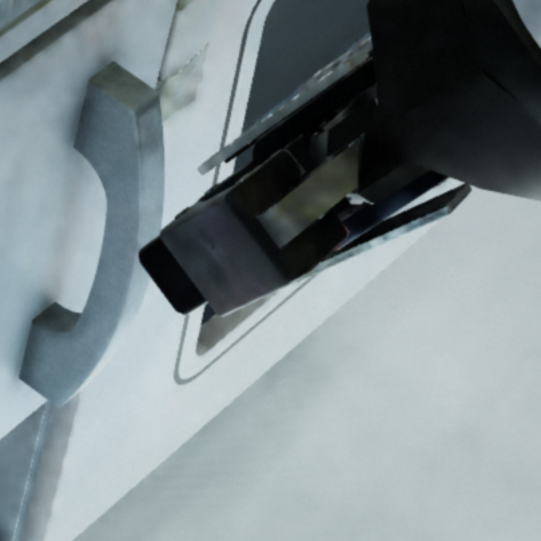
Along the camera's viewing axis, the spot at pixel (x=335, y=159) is 0.739 meters out.
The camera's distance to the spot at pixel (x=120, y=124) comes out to 0.830 meters.
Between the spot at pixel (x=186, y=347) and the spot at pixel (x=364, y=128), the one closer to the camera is the spot at pixel (x=364, y=128).
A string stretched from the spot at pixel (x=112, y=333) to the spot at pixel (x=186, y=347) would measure 0.157 meters.
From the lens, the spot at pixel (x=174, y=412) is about 1.066 meters away.
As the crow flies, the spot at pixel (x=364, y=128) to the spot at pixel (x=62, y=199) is 0.153 meters.
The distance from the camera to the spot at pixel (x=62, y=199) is 0.864 meters.
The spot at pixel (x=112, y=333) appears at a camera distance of 0.879 meters.
